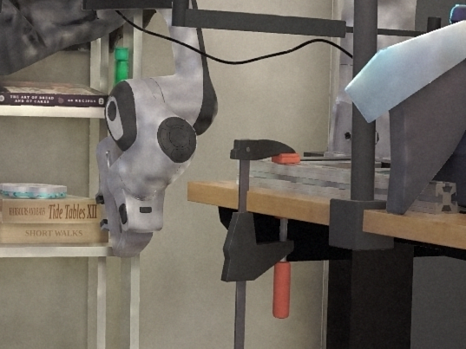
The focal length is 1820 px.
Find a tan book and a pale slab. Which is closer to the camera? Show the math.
Tan book: pixel (3, 210), depth ≈ 298.2 cm
Pale slab: pixel (443, 49), depth ≈ 224.1 cm
Compare the depths: 224.1 < 298.2
Answer: pale slab
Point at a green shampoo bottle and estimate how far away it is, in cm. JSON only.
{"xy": [121, 54], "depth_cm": 301.1}
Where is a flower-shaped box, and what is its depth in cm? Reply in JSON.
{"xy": [36, 186], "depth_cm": 304.4}
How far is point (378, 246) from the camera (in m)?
2.301
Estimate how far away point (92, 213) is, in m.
3.069
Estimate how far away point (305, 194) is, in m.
2.471
